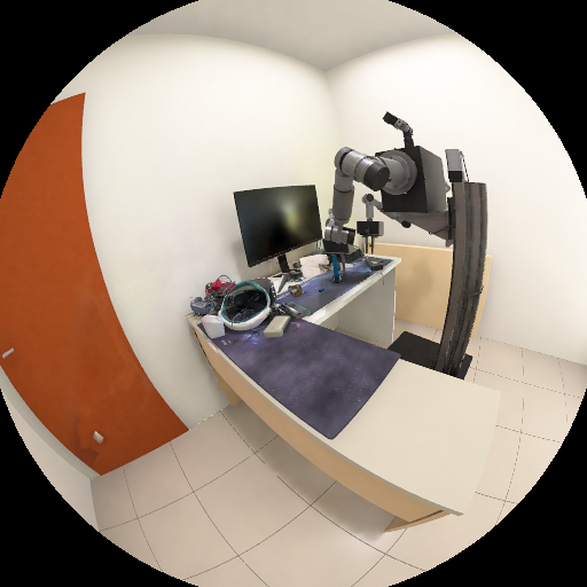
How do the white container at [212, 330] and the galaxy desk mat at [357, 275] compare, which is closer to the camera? The white container
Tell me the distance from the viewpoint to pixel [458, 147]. 96.2 cm
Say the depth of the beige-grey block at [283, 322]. 76.9 cm
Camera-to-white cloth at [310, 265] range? 130.7 cm
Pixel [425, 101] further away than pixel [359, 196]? No
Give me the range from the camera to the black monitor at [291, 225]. 118.4 cm
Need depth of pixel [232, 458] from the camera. 93.5 cm
